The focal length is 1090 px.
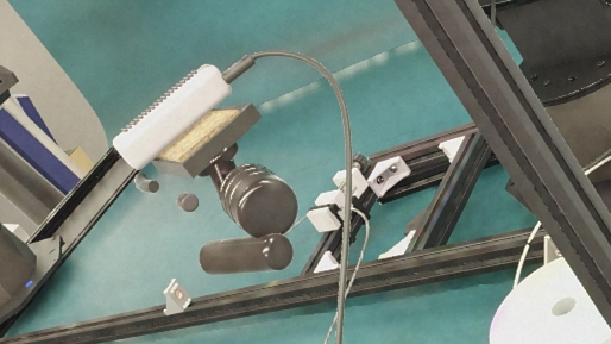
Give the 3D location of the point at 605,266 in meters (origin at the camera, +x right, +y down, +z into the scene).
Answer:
(0.128, 0.040, 0.467)

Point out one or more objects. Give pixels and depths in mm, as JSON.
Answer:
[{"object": "white bracket", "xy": [182, 299], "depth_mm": 1056}]

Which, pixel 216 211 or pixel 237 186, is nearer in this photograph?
pixel 237 186

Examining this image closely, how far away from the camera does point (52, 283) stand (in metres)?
1.455

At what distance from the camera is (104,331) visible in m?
1.147

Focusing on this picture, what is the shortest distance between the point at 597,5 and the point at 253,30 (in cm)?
84.9

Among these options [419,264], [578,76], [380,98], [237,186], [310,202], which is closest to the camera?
[237,186]

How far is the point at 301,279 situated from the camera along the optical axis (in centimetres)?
95.5

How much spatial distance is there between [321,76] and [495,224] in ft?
1.998

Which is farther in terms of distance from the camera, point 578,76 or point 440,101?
point 440,101

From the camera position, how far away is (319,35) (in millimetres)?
1489

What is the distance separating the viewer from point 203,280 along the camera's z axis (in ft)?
3.890

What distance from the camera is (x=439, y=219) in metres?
0.893

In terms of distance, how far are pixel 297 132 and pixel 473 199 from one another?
44.3 cm

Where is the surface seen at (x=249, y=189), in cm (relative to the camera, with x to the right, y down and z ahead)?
(-3.3, 1.0, 63.6)

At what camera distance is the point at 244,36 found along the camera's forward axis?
1.564 m

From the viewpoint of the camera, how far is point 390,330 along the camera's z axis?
0.882 metres

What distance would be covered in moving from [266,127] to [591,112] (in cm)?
74.7
